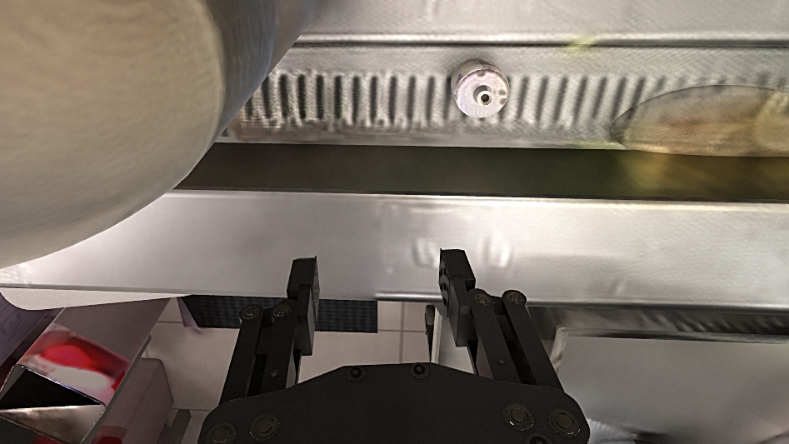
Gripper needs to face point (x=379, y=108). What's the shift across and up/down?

Right 9 mm, then up 6 mm.

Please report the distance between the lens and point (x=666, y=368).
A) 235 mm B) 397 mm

B) 397 mm

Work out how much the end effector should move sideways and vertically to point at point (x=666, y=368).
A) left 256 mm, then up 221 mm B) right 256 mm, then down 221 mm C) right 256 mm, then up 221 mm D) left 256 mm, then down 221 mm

B) right 256 mm, then down 221 mm

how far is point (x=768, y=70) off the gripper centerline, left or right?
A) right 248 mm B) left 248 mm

A) right 248 mm

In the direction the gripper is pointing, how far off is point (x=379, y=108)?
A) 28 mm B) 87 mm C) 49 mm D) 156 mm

D) 156 mm

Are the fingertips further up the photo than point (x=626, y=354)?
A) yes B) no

A) yes

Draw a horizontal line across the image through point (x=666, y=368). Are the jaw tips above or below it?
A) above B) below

A) above

